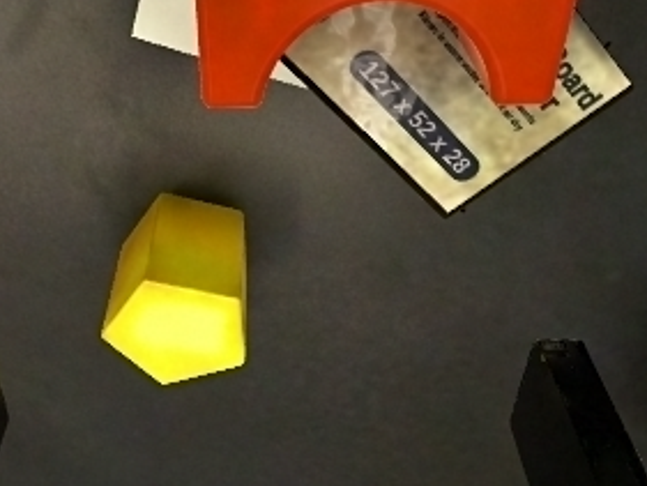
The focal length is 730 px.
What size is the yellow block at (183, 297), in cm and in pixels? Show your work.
Real size ≈ 5.4 cm
Opposite edges: (163, 384), (205, 203)
Size in pixels = sqrt((205 - 163)^2 + (384 - 203)^2) = 186 px
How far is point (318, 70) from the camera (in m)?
0.154
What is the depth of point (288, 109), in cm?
20.6
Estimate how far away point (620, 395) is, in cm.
28.0
